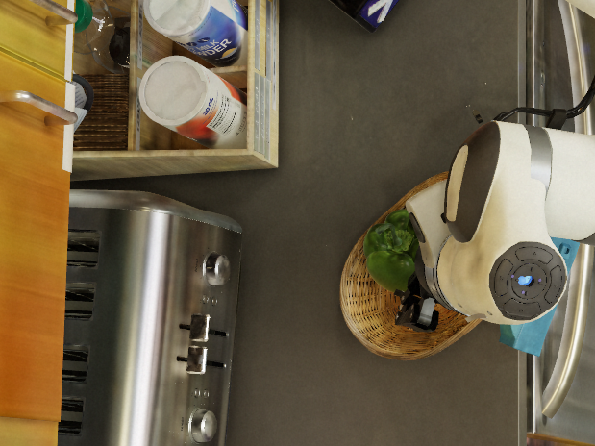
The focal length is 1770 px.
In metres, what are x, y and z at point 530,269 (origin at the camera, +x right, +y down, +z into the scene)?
(0.199, 0.040, 1.514)

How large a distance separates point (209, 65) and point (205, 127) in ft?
0.58

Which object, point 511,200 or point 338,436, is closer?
point 511,200

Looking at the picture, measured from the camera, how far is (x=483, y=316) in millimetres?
1554

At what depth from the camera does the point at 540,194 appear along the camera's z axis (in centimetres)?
153.8

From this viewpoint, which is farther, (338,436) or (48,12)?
(338,436)

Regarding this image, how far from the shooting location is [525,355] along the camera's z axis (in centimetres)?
192.9

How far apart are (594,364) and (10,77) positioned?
1.06m

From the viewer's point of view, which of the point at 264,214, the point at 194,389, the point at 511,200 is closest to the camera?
the point at 511,200

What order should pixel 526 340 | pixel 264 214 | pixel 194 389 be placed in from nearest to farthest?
pixel 526 340, pixel 194 389, pixel 264 214

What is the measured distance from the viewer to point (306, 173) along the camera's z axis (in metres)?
2.02

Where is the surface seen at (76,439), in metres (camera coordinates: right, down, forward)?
(-0.229, 0.224, 1.832)

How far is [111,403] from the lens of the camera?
182.8cm

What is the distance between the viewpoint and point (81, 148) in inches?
77.48

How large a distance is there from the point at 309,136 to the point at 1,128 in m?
0.61

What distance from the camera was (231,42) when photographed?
196.0cm

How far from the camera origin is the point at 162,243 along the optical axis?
1.86 metres

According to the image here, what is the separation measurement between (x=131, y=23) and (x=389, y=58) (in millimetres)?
294

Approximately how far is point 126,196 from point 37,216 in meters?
0.34

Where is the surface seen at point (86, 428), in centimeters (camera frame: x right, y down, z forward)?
(-21.9, 21.2, 183.1)

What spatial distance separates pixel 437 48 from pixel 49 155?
1.928 feet

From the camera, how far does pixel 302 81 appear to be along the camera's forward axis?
2.03m

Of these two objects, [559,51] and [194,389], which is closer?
[194,389]
